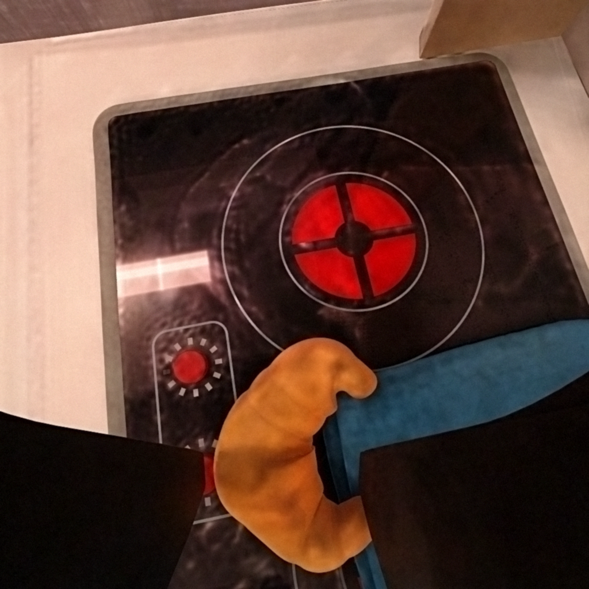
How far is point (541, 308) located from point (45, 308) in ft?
0.647

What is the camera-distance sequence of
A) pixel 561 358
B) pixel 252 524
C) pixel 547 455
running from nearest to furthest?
pixel 547 455 < pixel 252 524 < pixel 561 358

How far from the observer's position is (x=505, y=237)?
12.5cm

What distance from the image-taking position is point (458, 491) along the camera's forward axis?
37 mm

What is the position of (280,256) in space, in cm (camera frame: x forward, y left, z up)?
(12.3, 0.6, 1.5)

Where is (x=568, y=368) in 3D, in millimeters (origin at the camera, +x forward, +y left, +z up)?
(107, -97, -26)

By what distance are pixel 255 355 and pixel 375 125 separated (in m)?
0.113

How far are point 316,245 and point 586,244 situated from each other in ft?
0.380

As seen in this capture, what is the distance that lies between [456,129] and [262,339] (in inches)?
4.98

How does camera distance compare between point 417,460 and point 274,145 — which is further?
point 274,145

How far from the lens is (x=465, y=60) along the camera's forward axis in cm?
14.4

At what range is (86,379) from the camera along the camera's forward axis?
0.116 m

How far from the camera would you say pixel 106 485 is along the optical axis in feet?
0.143

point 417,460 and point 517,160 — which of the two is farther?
point 517,160

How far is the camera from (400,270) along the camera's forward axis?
0.400ft

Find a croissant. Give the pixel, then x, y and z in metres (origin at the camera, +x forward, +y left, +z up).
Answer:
(255, 480), at (0.081, 0.010, -0.050)

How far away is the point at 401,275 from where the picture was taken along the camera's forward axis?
0.121 meters

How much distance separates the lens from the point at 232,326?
0.383 ft
